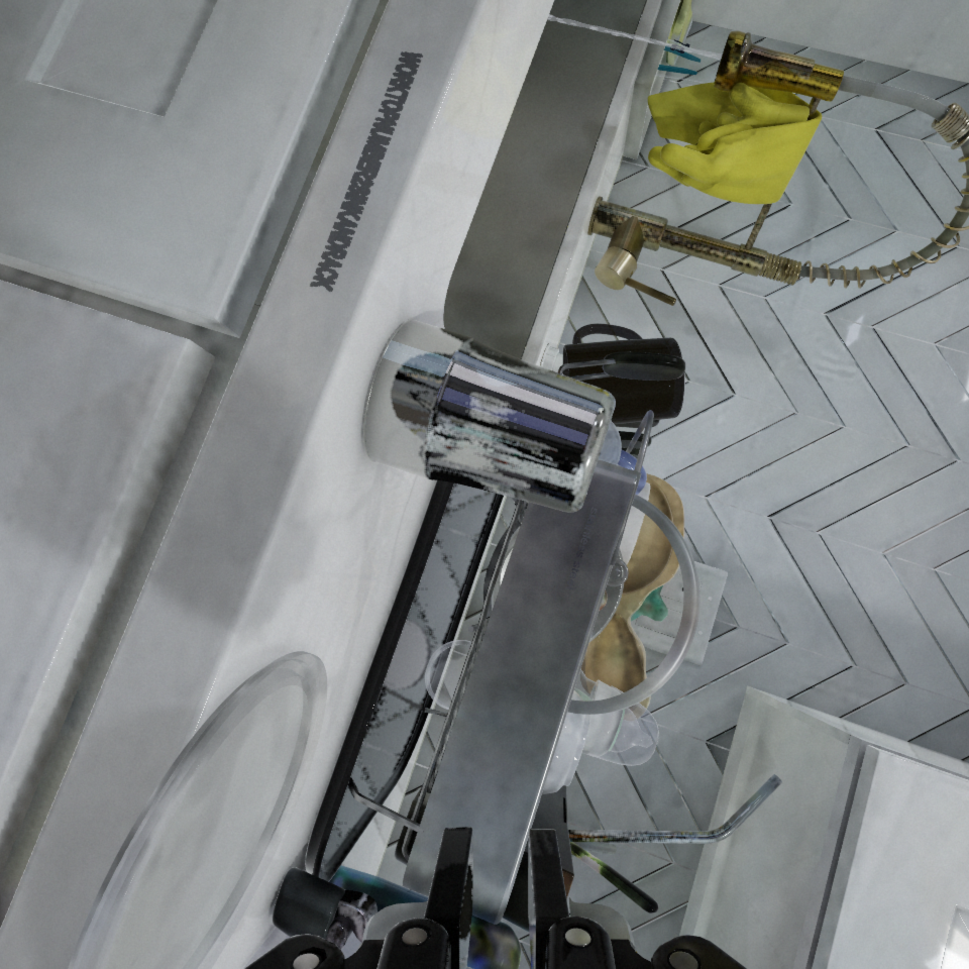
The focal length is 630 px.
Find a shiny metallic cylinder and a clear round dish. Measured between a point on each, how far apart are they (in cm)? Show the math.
Shiny metallic cylinder: pixel (476, 407), depth: about 25.6 cm
Clear round dish: pixel (193, 865), depth: about 22.4 cm
Gap across the image: about 19.4 cm
Depth gap = 25.6 - 22.4 = 3.2 cm
Straight-line distance = sqrt(gap across the image^2 + depth gap^2) = sqrt(19.4^2 + 3.2^2) = 19.7 cm
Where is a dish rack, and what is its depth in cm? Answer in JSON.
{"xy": [526, 712], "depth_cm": 38.4}
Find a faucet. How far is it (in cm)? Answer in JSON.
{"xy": [639, 226], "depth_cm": 79.6}
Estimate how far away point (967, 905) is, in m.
0.460
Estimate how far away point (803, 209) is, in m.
0.905
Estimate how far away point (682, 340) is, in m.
0.883
